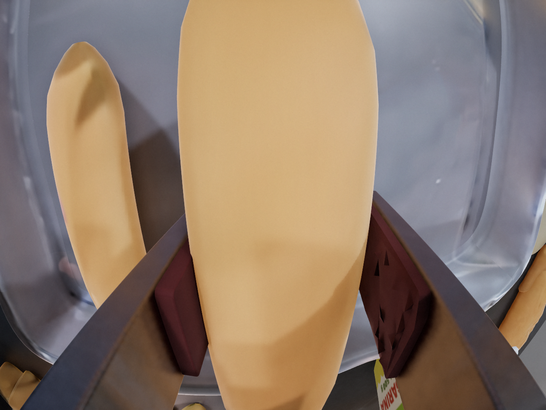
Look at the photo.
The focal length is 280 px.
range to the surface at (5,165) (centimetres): 9.6
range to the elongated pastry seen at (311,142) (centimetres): 3.6
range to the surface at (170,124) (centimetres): 12.3
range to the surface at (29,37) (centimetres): 9.0
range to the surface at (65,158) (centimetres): 7.7
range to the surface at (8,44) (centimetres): 8.4
